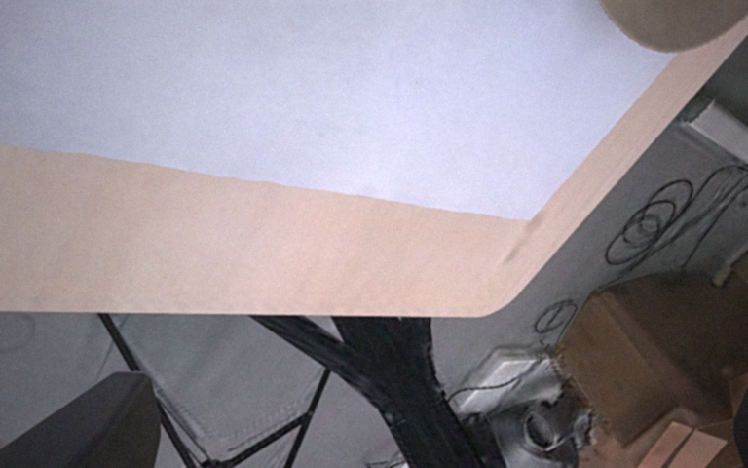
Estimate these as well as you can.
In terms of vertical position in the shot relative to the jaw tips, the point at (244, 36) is further up.
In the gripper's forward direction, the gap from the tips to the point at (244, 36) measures 19 cm.
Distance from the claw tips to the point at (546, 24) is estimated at 26 cm.
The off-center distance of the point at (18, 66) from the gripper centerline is 12 cm to the left.
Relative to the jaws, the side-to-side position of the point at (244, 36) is 5 cm to the left.
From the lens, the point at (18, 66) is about 23 cm away.
